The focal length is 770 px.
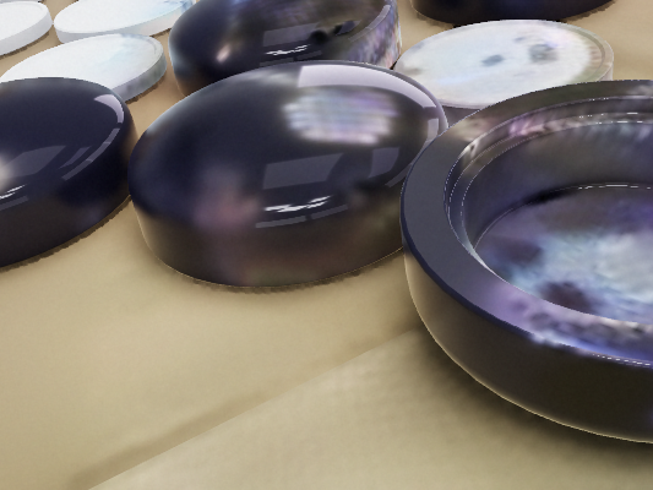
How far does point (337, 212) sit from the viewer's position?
12.5 centimetres

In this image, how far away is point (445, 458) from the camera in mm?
98

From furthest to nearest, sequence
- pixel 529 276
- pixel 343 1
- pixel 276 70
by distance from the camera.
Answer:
pixel 343 1 → pixel 276 70 → pixel 529 276

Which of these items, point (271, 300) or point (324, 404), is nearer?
point (324, 404)

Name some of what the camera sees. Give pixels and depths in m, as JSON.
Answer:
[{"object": "dark round disc", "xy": [215, 195], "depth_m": 0.128}]

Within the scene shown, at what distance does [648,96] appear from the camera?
4.75 inches

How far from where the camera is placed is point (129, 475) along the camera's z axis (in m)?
0.103

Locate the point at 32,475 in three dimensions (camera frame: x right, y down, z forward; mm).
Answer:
(-41, 32, 106)

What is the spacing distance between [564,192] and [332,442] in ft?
0.193

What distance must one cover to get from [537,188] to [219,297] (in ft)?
0.186

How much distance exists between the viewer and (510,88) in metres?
0.168

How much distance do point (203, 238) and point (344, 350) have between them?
31 mm

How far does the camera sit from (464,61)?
0.603 feet

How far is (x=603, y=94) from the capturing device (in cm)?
12.3

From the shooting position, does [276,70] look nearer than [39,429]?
No

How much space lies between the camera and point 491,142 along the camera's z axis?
0.395ft

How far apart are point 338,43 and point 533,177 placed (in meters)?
0.076

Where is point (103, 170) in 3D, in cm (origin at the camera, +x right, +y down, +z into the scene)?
(-4.6, -1.5, 15.6)
